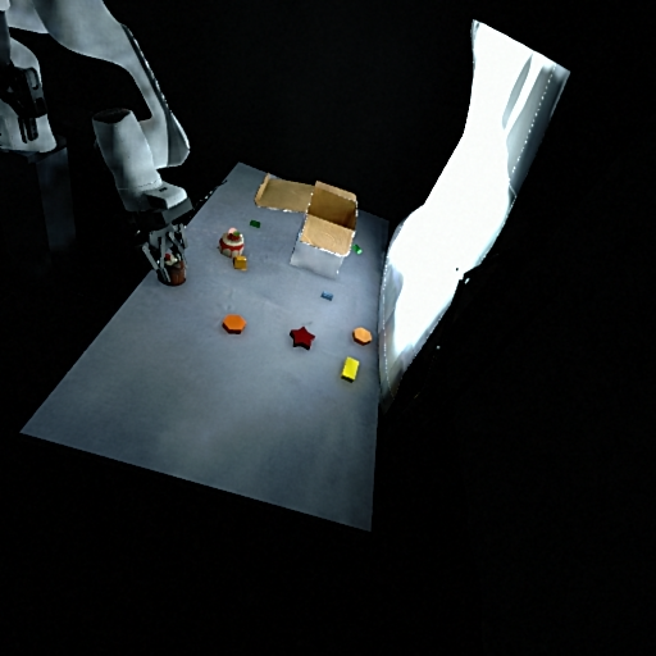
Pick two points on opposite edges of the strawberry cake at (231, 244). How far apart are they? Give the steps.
Real size ≈ 7.5 cm
Edge pixels: (225, 256), (239, 232)
Size in the image = √((239 − 225)² + (256 − 232)²) = 28 px
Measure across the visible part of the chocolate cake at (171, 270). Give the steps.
Real size ≈ 7.8 cm
Edge pixels: (171, 252), (171, 286)
Size in the image = 286 − 252 = 34 px
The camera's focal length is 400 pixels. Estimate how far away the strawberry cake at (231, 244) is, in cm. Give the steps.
Depth = focal length × real size / size in the image = 400 × 7.5 / 28 = 107.1 cm
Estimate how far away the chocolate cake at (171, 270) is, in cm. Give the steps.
Depth = focal length × real size / size in the image = 400 × 7.8 / 34 = 91.8 cm
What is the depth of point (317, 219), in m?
1.05
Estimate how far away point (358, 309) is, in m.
1.11
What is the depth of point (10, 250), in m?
1.30
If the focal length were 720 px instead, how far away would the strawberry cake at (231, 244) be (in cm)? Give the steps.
Depth = focal length × real size / size in the image = 720 × 7.5 / 28 = 192.9 cm
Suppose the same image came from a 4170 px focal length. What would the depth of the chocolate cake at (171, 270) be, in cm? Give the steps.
Depth = focal length × real size / size in the image = 4170 × 7.8 / 34 = 956.6 cm
